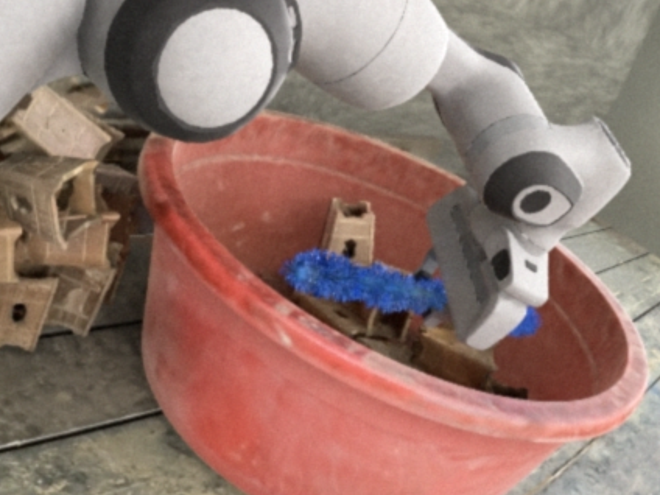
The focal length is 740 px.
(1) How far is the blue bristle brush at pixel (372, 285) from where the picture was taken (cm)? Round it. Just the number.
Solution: 83
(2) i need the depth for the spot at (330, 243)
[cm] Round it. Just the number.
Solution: 127
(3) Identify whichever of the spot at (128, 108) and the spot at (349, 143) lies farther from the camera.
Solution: spot at (349, 143)
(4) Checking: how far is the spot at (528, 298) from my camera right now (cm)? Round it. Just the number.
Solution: 75
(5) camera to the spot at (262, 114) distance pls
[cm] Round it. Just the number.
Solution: 120
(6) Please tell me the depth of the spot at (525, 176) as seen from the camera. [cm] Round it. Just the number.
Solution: 65
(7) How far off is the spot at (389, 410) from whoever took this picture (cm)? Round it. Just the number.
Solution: 73
